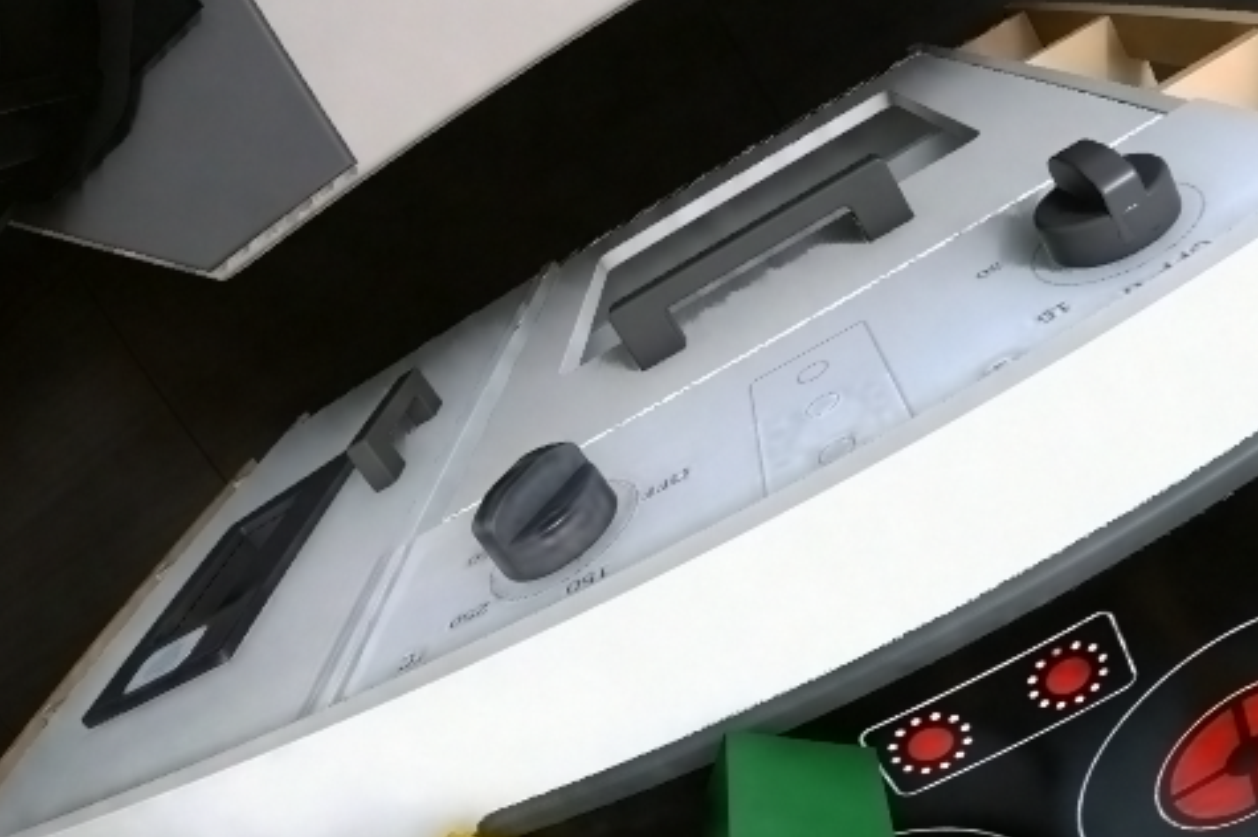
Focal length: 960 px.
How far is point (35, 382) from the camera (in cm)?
80.0
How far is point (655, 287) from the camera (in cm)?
35.5
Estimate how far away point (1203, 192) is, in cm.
22.8
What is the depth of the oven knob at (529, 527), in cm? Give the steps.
Real size ≈ 3.9 cm
Edges: (495, 562), (592, 465)
Size in the image = √((592 - 495)² + (562 - 465)²) = 137 px
Depth = focal length · real size / size in the image = 960 · 3.9 / 137 = 27.3 cm
